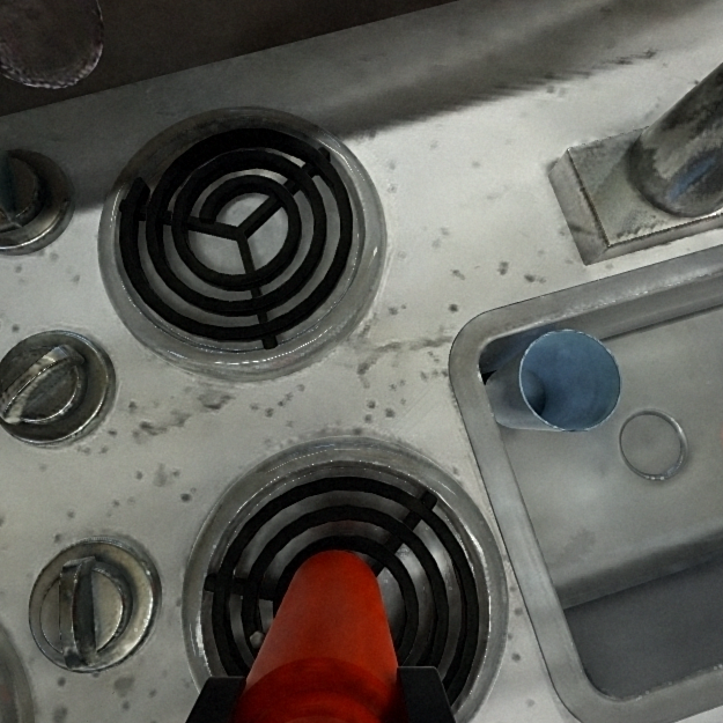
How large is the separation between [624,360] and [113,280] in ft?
0.950

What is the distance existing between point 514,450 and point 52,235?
10.68 inches

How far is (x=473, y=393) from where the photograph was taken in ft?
0.598

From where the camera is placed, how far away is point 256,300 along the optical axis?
0.562ft

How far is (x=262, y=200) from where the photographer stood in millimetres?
193

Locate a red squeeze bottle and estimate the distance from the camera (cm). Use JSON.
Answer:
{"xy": [322, 709], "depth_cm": 5.9}

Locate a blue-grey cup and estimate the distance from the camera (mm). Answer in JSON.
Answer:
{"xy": [572, 393], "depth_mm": 224}

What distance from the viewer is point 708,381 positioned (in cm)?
25.8

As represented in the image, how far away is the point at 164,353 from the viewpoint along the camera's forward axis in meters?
0.172

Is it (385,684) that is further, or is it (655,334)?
(655,334)

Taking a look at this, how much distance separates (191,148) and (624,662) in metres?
0.304

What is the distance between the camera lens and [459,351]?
187 millimetres

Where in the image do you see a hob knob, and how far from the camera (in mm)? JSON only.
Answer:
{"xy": [0, 183], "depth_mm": 181}

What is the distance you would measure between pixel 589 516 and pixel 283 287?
22.0 centimetres

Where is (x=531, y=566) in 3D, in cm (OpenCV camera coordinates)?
(7.2, 8.8, 16.7)

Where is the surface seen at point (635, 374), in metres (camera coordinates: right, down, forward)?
(0.172, 0.009, 0.257)

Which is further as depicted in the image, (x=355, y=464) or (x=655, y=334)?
(x=655, y=334)

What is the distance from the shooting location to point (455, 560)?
0.496 ft

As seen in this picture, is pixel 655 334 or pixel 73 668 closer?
pixel 73 668

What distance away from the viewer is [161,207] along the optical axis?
0.592ft
